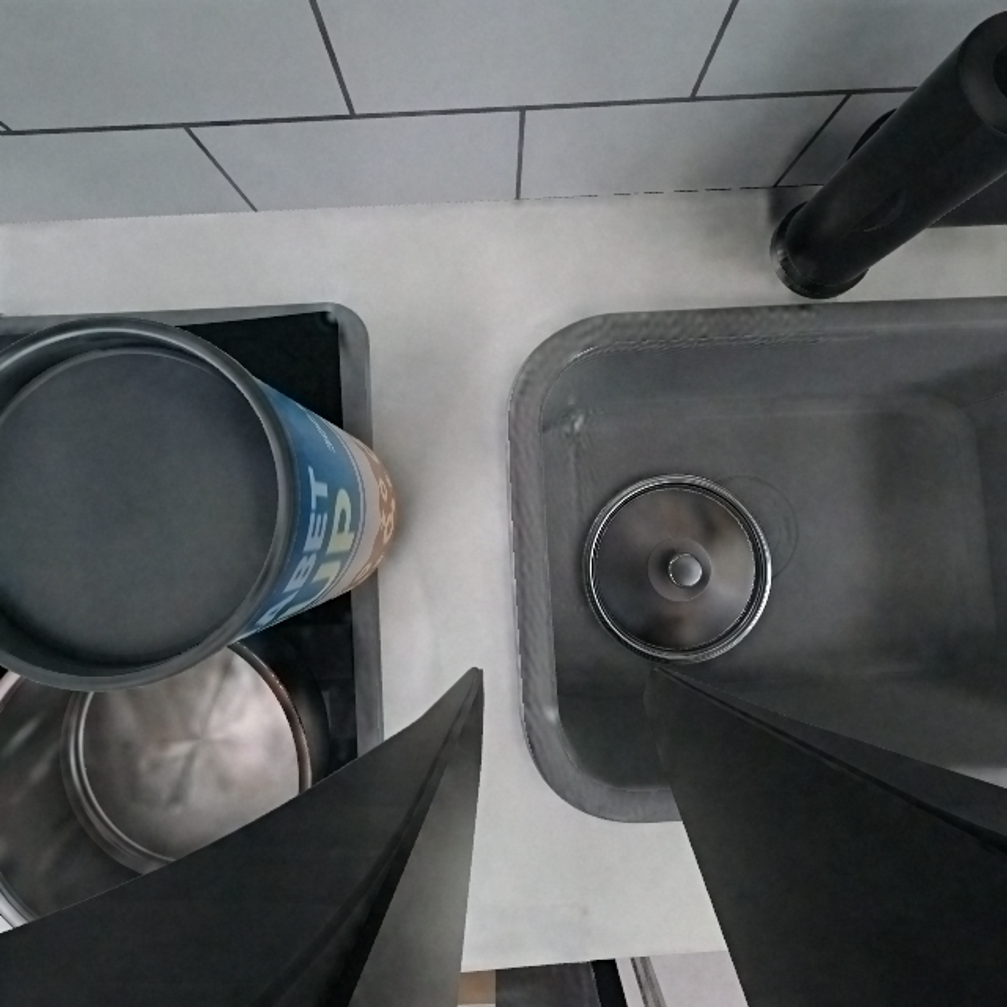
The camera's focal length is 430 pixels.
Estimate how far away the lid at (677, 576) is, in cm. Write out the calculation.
Real size ≈ 9.6 cm
Opposite edges: (677, 473), (677, 665)
Size in the image = 665 - 473 = 192 px
Distance from the camera = focal length × real size / size in the image = 430 × 9.6 / 192 = 21.5 cm
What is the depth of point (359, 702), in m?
0.150
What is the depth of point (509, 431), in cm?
15.5
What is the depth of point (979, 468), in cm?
21.7
